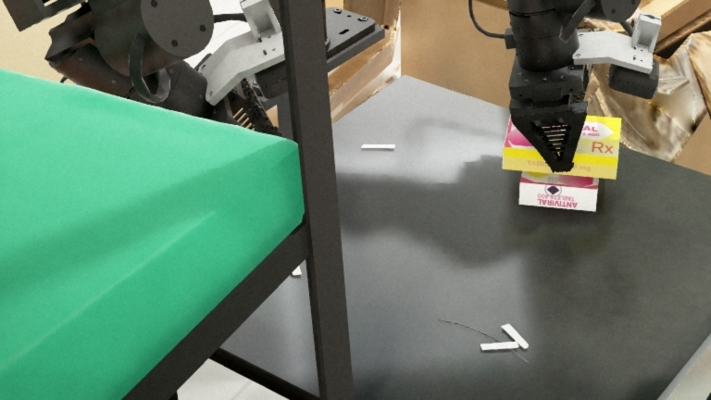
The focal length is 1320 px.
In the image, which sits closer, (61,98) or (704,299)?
(61,98)

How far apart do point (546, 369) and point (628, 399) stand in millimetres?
69

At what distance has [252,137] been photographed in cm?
75.2

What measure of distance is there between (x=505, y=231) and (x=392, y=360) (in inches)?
8.09

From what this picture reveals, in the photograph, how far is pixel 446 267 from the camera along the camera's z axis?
3.824 ft

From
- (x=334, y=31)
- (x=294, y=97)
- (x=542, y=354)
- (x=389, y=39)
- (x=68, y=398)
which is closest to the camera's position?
(x=68, y=398)

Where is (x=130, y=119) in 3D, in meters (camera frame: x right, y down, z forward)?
(-0.133, -0.047, 0.779)

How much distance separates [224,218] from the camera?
27.41 inches

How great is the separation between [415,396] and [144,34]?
0.37 meters

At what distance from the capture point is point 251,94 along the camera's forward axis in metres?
1.02

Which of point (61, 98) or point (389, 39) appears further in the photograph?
point (389, 39)

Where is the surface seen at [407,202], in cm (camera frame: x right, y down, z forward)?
(4.9, 0.2, 125.2)

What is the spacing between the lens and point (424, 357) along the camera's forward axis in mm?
1066

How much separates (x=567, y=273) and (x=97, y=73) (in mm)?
462

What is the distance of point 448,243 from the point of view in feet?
3.92

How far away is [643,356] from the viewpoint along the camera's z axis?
1059mm

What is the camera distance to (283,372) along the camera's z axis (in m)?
1.06
